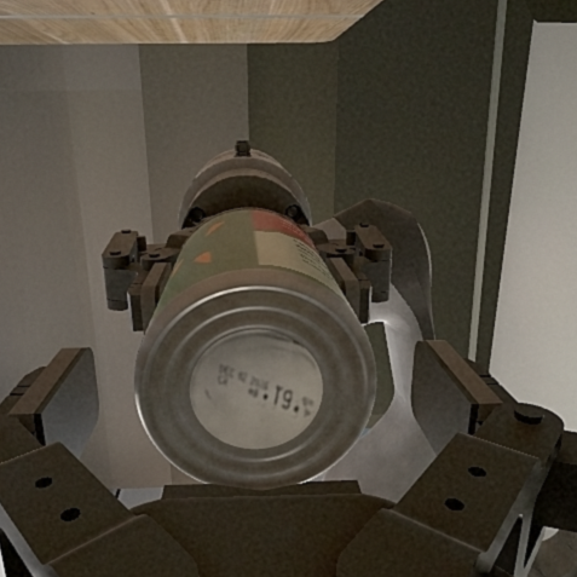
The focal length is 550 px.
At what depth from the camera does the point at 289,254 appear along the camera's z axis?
0.520 feet

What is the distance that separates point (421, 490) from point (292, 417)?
0.241 ft

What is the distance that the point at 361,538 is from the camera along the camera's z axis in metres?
0.062

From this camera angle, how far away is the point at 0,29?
0.671 m

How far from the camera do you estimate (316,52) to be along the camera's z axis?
6.256ft

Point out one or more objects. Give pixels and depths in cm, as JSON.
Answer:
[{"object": "soup can", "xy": [244, 410], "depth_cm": 14.4}]

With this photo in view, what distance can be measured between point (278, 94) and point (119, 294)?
1.833 meters

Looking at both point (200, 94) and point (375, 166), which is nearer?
point (200, 94)

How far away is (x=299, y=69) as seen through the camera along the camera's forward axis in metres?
1.917

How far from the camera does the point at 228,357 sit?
0.139 m

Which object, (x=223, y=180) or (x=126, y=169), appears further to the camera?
(x=126, y=169)

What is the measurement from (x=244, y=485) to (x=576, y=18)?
5.552ft

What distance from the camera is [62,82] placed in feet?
5.961

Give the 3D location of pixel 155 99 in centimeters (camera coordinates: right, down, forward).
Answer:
(-45.5, -64.3, 185.7)

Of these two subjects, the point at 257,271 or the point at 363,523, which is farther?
the point at 257,271

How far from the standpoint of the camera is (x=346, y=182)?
2.035 metres

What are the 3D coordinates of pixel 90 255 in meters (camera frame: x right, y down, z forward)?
(-0.736, -0.121, 1.991)
